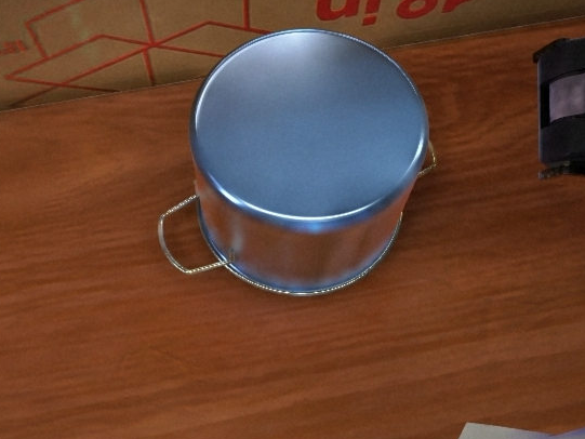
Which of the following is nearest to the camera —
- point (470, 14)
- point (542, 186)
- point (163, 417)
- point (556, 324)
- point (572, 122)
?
point (572, 122)

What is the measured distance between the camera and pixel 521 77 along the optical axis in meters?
0.320

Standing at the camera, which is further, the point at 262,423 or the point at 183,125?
the point at 183,125

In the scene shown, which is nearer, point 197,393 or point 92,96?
point 197,393

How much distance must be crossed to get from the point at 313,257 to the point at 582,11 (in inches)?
9.23

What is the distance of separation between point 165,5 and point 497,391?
0.223 metres

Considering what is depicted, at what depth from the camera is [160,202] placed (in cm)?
28.3

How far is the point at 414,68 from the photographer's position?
321mm

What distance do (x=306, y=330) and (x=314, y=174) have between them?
0.080 meters

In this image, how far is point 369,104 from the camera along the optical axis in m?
0.226

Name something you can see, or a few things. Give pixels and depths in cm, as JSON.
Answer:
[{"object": "silver pot", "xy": [321, 204], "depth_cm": 20.8}]

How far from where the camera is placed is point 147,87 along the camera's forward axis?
0.323 meters

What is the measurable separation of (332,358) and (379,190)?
8.3cm

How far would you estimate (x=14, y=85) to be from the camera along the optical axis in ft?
0.977

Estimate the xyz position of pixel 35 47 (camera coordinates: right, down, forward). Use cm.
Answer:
(-12.3, -8.2, 27.8)

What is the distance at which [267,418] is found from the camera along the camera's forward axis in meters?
0.245

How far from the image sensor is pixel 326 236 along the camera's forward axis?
21.3 cm

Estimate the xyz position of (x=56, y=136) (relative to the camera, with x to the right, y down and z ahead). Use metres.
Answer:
(-0.120, -0.042, 0.297)
